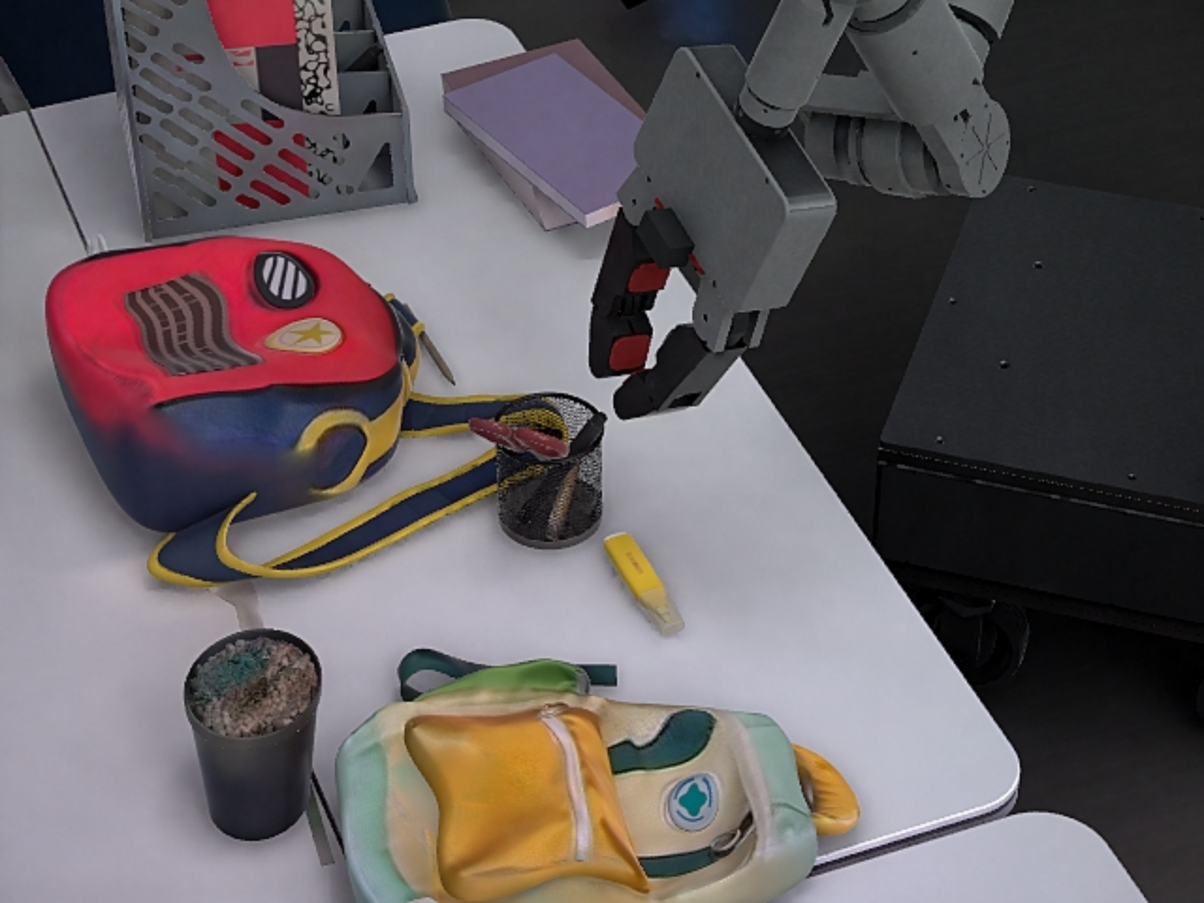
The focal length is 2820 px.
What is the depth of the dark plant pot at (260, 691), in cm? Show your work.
Actual size ~ 15.6 cm
Edges: (253, 628), (253, 840)
Size in the image = 840 - 628 = 212 px
Distance = focal length * actual size / size in the image = 2820 * 15.6 / 212 = 207.5 cm
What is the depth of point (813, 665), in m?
2.200
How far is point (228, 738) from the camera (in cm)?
200.0
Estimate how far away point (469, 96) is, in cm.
271.8
